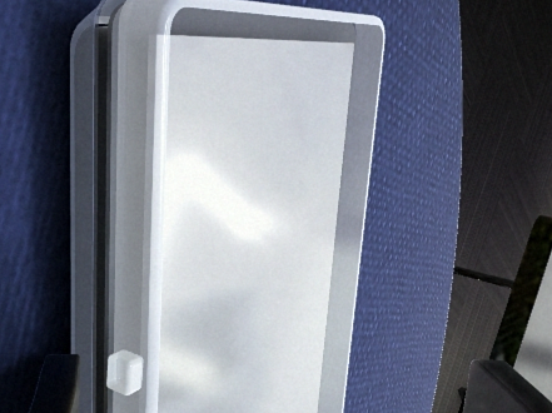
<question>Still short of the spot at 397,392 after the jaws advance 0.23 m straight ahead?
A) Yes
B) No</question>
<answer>B</answer>
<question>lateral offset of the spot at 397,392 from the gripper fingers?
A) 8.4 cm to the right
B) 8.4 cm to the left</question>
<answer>A</answer>
